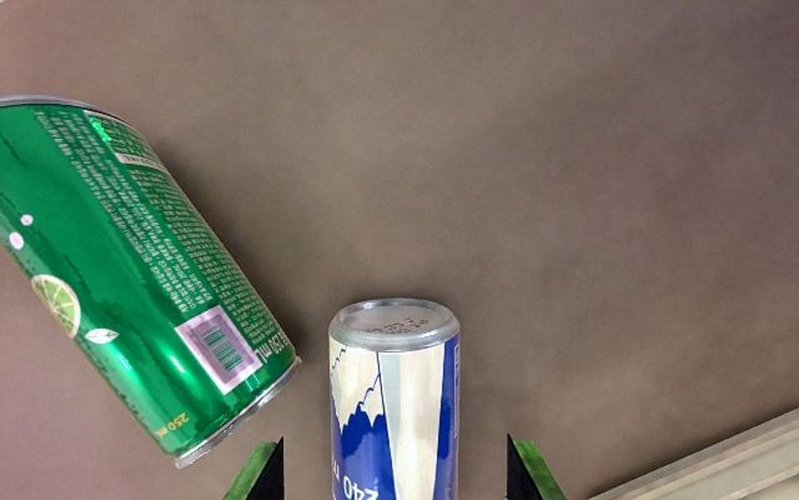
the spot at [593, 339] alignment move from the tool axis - right by 104 millimetres and up by 33 millimetres
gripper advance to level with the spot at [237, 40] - 27 millimetres
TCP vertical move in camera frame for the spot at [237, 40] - up
